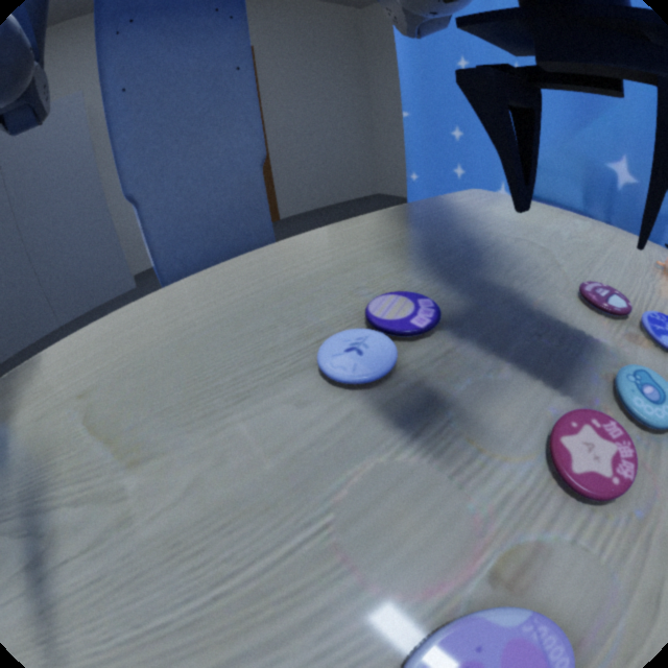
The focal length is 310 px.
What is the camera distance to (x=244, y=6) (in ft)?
0.720

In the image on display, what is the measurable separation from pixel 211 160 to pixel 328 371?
0.300m

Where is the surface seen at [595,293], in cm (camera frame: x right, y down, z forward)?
(21.3, -3.3, 19.1)

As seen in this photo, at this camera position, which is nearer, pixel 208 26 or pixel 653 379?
pixel 653 379

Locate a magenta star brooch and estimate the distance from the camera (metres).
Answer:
(607, 452), 0.093 metres

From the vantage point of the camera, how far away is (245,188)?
0.349 metres

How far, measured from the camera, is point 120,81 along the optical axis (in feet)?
0.646

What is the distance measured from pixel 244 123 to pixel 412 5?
0.258m

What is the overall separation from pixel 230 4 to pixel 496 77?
360 mm

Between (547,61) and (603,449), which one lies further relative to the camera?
(603,449)

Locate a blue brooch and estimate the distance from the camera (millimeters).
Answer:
[648, 407], 102 millimeters

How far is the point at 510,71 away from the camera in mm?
94

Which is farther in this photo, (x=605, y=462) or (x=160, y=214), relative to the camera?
(x=160, y=214)

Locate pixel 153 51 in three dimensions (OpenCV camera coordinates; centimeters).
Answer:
(-19.4, -30.4, 19.8)

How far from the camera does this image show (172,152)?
275 millimetres

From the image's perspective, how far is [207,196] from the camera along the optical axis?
32.5 cm

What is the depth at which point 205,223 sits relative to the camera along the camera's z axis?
338 millimetres

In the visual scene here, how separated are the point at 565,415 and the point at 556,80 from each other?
0.550 feet

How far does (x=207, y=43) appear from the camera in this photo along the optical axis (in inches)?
8.90
